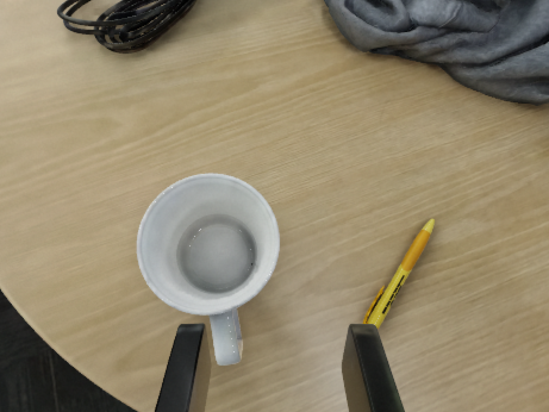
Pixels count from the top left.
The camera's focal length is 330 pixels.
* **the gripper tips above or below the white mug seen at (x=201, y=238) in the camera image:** Below
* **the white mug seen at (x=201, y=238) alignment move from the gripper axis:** Left by 2 inches and down by 4 inches
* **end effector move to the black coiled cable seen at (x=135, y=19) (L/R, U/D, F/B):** Left by 5 inches, up by 3 inches and forward by 12 inches
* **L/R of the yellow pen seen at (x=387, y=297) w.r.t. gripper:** Right
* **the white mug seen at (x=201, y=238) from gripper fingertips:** 8 inches
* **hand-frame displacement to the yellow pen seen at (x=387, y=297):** Right by 4 inches, down by 6 inches and forward by 6 inches
